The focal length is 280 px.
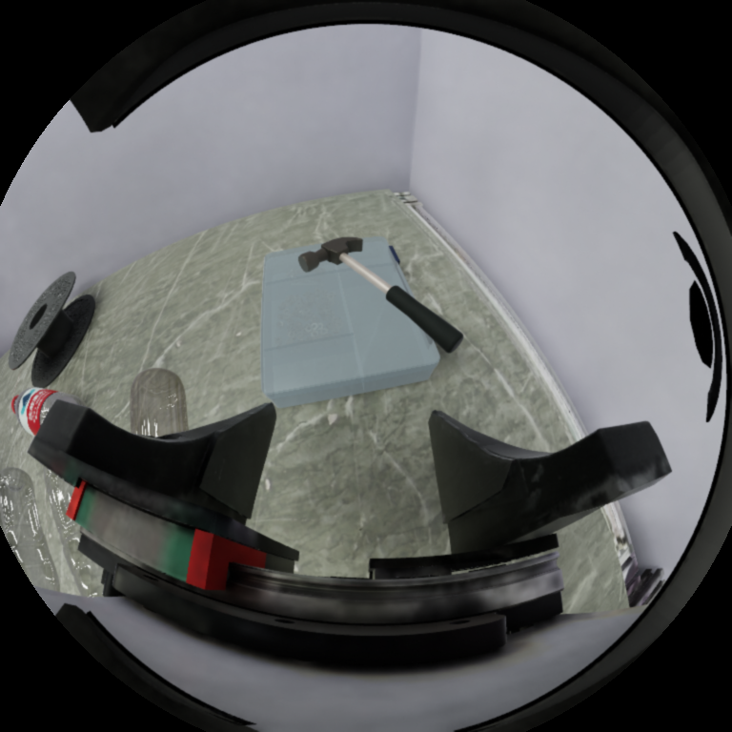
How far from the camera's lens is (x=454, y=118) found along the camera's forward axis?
0.851ft

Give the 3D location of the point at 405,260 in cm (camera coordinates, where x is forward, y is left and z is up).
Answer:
(32.0, -4.9, 13.0)

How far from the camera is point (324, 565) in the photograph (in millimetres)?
158

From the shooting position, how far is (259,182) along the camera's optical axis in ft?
1.178

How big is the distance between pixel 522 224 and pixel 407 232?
0.162 metres

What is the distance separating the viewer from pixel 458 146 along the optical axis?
0.284 m

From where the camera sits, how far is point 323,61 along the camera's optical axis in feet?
0.702

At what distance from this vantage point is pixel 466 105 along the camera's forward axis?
226 mm

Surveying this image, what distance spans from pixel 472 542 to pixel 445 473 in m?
0.038

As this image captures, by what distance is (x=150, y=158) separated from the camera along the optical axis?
24.1cm

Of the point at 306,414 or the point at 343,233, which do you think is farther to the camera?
the point at 343,233

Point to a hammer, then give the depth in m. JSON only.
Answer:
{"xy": [425, 318], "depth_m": 0.207}

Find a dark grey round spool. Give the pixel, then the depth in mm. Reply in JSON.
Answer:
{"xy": [65, 331], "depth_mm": 253}

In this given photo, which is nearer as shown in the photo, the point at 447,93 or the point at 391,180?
the point at 447,93

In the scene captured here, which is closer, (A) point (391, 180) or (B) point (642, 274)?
(B) point (642, 274)

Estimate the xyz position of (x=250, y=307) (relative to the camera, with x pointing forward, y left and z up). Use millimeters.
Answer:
(279, 127, 64)

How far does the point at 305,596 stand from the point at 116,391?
1.115 feet

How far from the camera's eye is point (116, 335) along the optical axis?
0.865ft

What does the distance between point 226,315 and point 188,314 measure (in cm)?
5.8
